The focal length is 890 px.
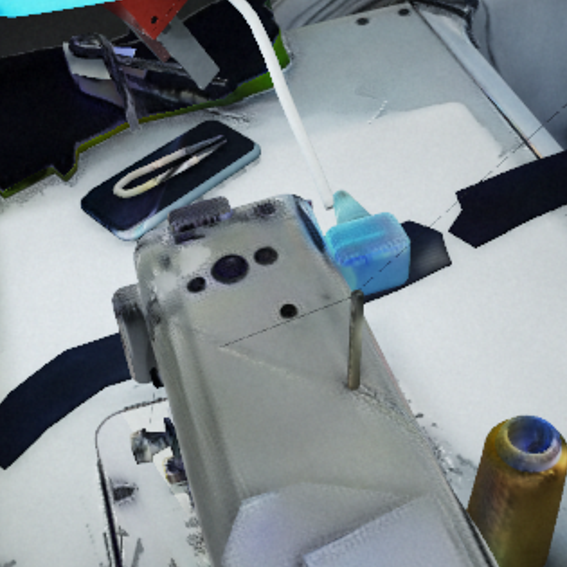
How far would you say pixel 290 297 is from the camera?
0.375 m

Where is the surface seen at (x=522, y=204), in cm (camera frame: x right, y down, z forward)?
(18.4, -6.1, 70.7)

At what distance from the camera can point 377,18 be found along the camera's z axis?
3.025ft

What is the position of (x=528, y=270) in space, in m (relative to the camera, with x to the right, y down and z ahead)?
(0.177, -0.009, 0.663)

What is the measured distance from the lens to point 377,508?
0.301 meters

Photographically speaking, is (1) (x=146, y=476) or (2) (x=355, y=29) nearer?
(1) (x=146, y=476)

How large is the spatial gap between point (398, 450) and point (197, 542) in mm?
244

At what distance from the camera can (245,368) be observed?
351 mm

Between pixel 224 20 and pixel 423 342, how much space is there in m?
0.390

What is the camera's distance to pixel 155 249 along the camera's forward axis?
1.319 feet

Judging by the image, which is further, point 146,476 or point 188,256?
point 146,476

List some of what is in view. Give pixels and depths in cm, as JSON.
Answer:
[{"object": "blue lamp", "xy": [373, 242], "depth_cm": 40.3}, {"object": "black phone", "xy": [204, 175], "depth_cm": 75.2}, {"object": "yellow thread cone", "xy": [519, 495], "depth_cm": 43.9}]

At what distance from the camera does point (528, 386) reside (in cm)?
59.1

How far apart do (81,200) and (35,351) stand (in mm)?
158

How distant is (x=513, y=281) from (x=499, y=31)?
0.421m

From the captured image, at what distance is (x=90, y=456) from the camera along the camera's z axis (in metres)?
0.574

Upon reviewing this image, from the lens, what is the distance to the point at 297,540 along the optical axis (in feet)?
0.965

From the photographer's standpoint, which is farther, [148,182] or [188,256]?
[148,182]
